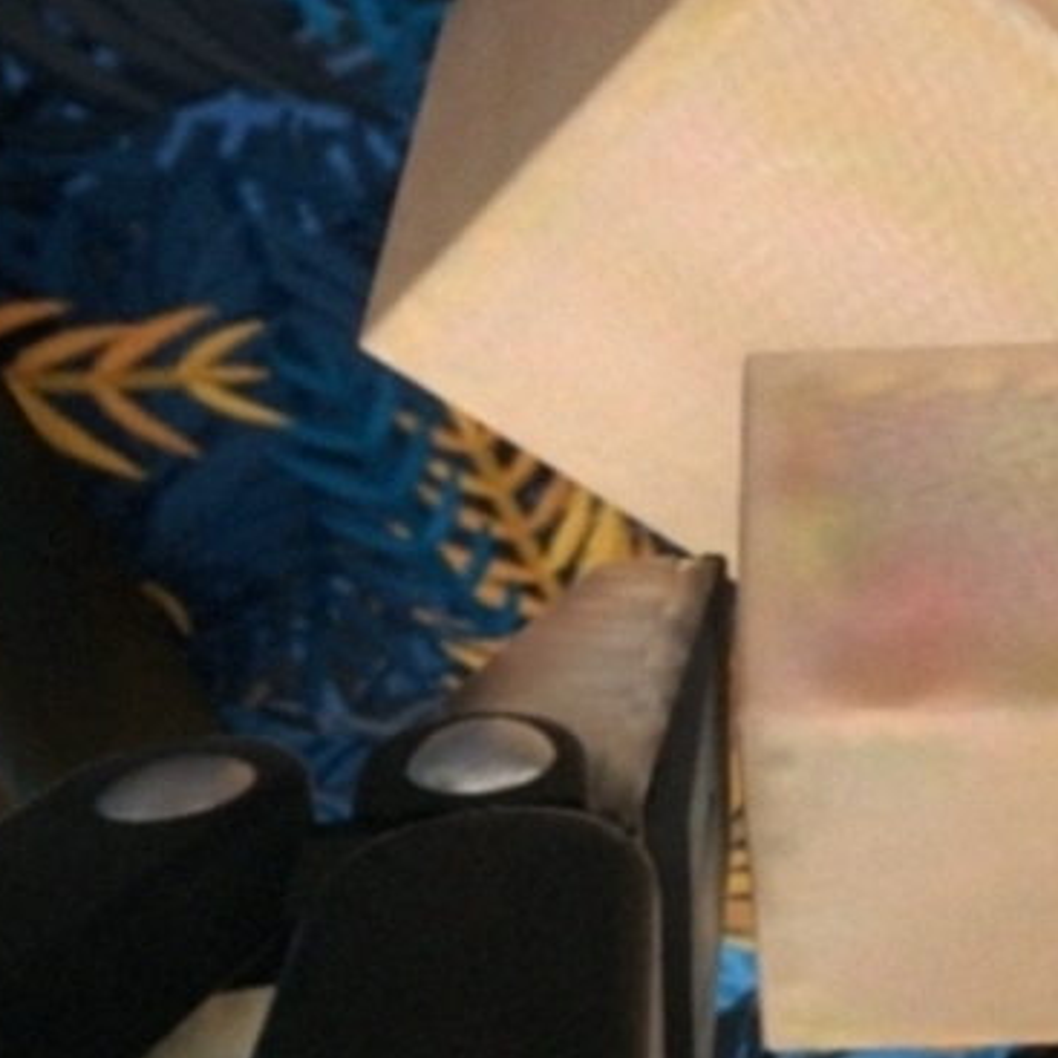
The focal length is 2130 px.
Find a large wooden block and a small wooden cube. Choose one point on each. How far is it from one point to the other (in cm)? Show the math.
Large wooden block: pixel (984, 18), depth ≈ 15.9 cm
Small wooden cube: pixel (970, 618), depth ≈ 11.1 cm
Gap in the image plane ≈ 4.1 cm
Depth gap = 15.9 − 11.1 = 4.8 cm
Total distance = √(gap in the image plane² + depth gap²) = √(4.1² + 4.8²) = 6.3 cm
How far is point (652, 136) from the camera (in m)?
0.17
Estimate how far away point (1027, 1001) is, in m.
0.12
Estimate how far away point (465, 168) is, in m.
0.18
